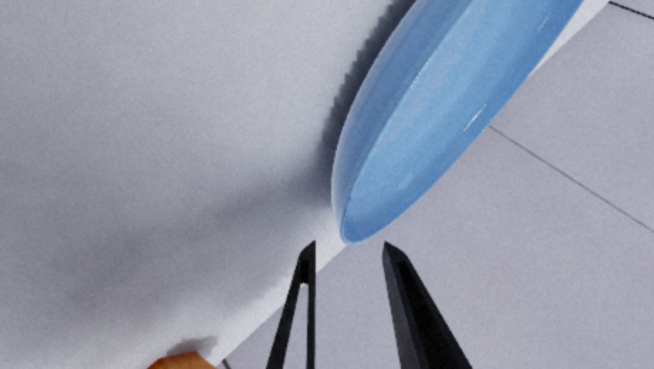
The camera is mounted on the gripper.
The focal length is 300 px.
Query: Which one is deeper in the image, pixel (512, 268) or the blue plate at (404, 134)?
(A) pixel (512, 268) (B) the blue plate at (404, 134)
Result: (A)
Query: Does pixel (0, 345) lie beyond 5 centimetres of the camera?
(A) No (B) Yes
Result: (B)
Query: Which is more close to camera, pixel (651, 121) or pixel (511, 23)?
(A) pixel (511, 23) (B) pixel (651, 121)
Result: (A)
